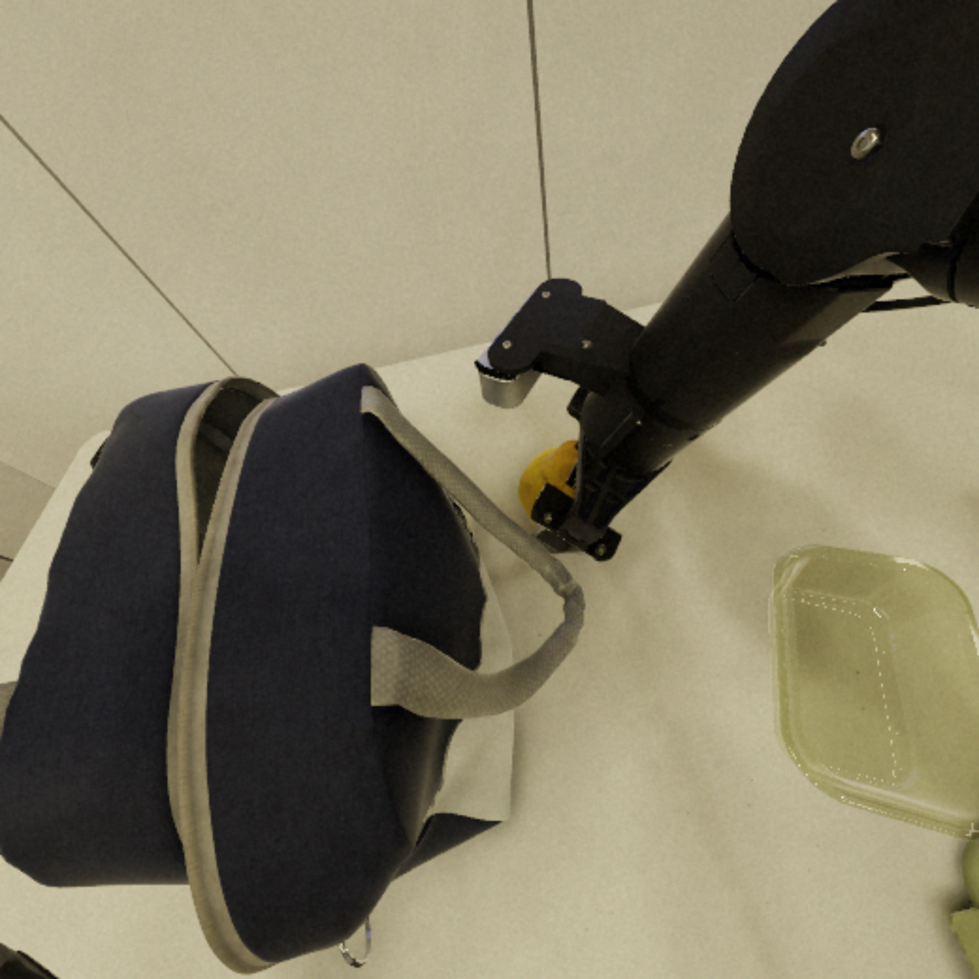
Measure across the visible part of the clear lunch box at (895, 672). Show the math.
True size ≈ 13.9 cm
Edge pixels: (891, 555), (901, 820)
Size in pixels = √((901 − 891)² + (820 − 555)²) = 265 px
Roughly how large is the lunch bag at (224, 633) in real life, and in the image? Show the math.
True size ≈ 22.9 cm
Edge pixels: (54, 555), (511, 766)
Size in pixels = √((511 − 54)² + (766 − 555)²) = 503 px
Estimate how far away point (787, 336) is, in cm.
13.3
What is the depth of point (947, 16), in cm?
7.7
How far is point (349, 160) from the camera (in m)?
0.350
